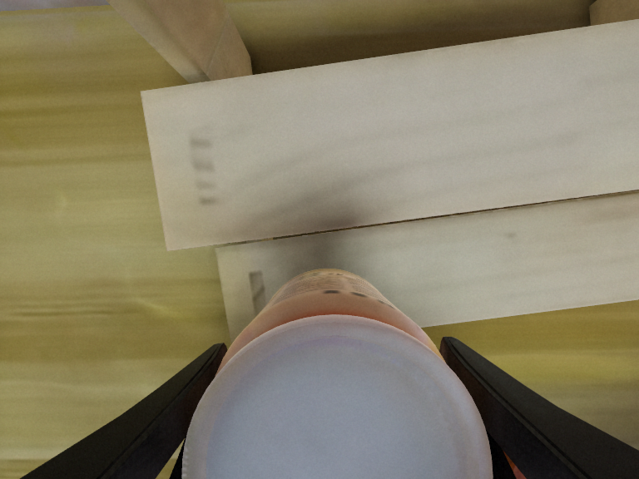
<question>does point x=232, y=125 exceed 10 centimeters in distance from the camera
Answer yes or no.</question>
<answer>Yes</answer>
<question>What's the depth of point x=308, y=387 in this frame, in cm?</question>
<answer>About 6.3 centimeters</answer>
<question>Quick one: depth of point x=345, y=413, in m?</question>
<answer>About 0.063 meters</answer>
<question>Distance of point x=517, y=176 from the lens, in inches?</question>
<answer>About 5.2 inches</answer>
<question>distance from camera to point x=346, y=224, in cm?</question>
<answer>About 13.5 centimeters</answer>
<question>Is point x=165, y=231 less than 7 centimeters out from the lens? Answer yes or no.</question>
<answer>No</answer>
